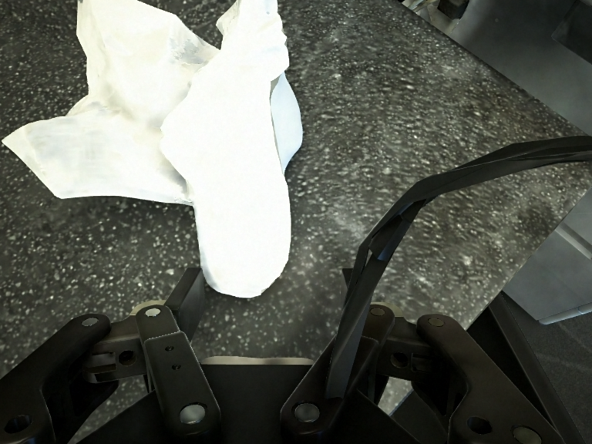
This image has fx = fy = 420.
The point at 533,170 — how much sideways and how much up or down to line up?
It needs 16.6 cm to the right and 3.4 cm up.
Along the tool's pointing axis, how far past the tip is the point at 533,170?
Roughly 9.2 cm.
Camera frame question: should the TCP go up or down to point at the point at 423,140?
Shift up.
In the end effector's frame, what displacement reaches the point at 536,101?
The fingertips will meet the point at 536,101 after a gripper-frame move of 18.1 cm to the right, 7.7 cm up and 13.0 cm forward.
